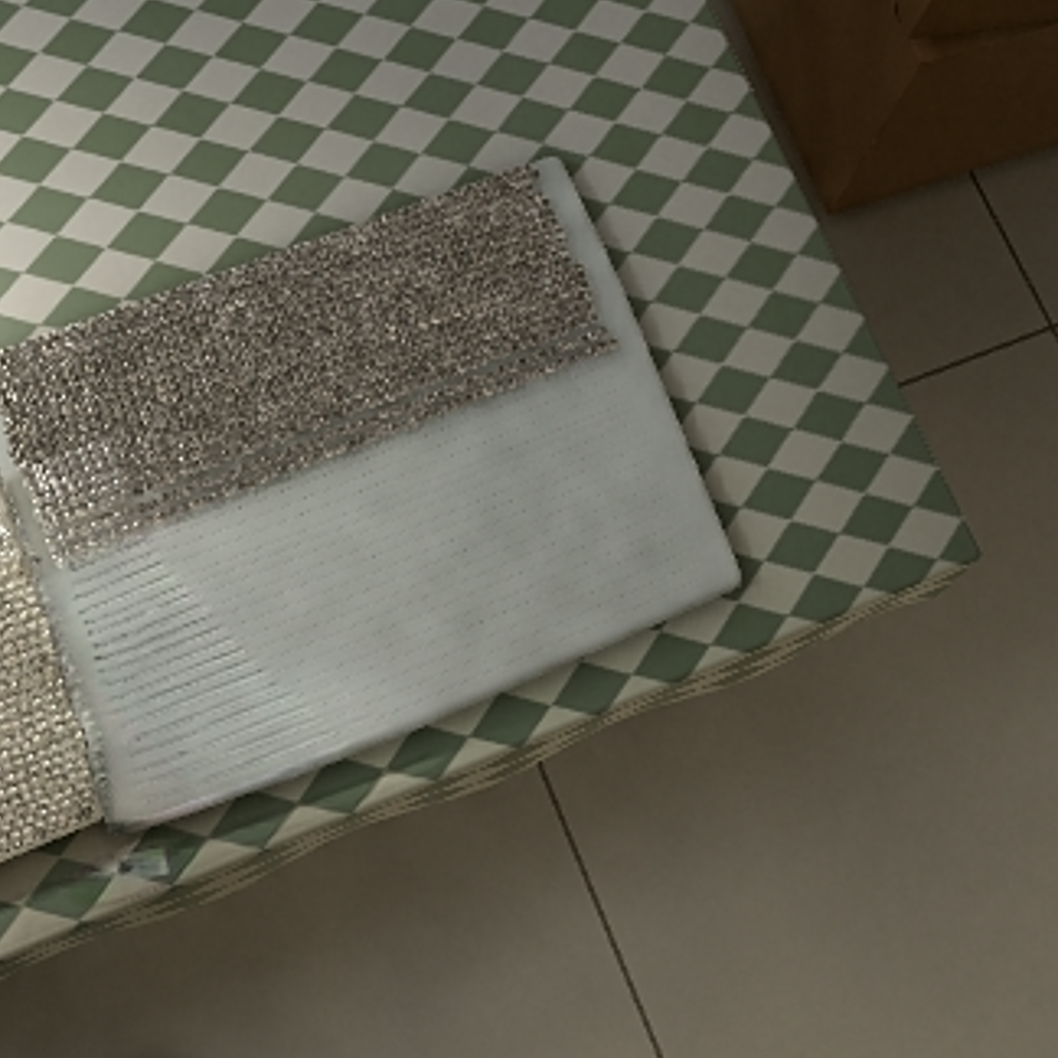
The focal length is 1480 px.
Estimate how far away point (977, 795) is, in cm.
166.6
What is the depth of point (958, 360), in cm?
181.0
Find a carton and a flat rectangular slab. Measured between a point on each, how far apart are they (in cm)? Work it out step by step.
Carton: at (906, 122), depth ≈ 165.0 cm
Flat rectangular slab: at (344, 422), depth ≈ 93.7 cm
Difference across the image ≈ 65.2 cm
Depth difference = 165.0 - 93.7 = 71.3 cm
Straight-line distance = √(difference across the image² + depth difference²) = √(65.2² + 71.3²) = 96.6 cm
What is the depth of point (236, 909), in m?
1.555
